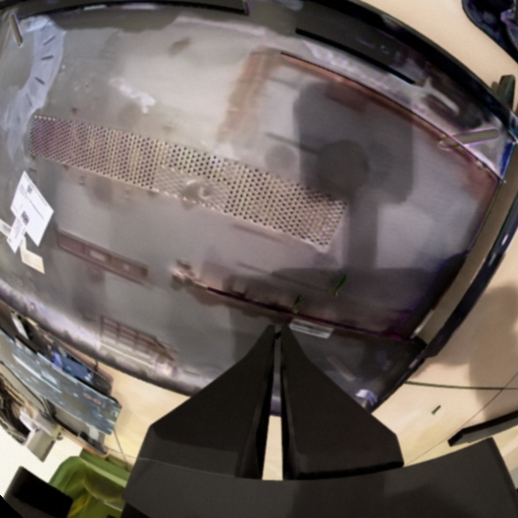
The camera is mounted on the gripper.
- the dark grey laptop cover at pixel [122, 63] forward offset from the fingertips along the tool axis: 6 millimeters
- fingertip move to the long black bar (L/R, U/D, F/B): 246 millimeters to the right, 213 millimeters down, 6 millimeters forward
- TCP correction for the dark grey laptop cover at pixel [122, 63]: 65 millimeters to the left, 120 millimeters up
